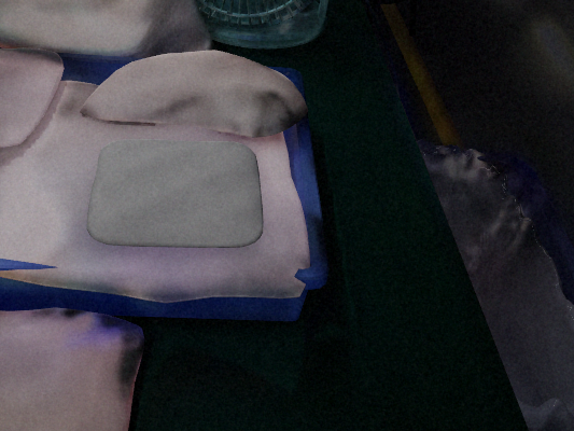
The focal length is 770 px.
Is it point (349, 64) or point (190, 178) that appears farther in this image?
point (349, 64)

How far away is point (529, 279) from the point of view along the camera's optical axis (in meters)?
1.00

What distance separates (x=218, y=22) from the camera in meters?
0.63

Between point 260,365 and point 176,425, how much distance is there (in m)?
0.05

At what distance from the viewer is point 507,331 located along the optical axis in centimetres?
103.4

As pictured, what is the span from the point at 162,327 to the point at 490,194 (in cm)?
85.3

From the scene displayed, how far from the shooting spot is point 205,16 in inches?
24.68

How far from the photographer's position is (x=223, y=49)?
62.6 centimetres

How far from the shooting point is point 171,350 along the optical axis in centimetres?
37.2

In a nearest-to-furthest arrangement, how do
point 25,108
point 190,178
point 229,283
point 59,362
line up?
1. point 59,362
2. point 229,283
3. point 190,178
4. point 25,108

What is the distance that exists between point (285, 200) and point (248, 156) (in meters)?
0.03

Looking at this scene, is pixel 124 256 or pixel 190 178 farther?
pixel 190 178

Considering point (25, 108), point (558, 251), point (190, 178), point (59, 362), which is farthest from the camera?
point (558, 251)

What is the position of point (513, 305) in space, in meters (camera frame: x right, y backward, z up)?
(0.301, -1.032, -0.120)

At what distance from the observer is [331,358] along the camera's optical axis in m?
0.38

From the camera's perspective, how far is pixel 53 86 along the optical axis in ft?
1.47

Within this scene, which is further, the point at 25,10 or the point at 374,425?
the point at 25,10

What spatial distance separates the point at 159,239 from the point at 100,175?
0.185 ft

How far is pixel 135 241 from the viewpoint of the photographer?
1.157 ft

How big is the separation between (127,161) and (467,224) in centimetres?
88.9

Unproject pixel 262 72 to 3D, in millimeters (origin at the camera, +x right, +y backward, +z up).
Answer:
(-15, -455, 84)

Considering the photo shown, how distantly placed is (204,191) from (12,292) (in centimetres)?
10.3

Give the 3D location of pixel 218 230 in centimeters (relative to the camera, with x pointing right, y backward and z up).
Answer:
(-3.2, -36.2, -0.7)
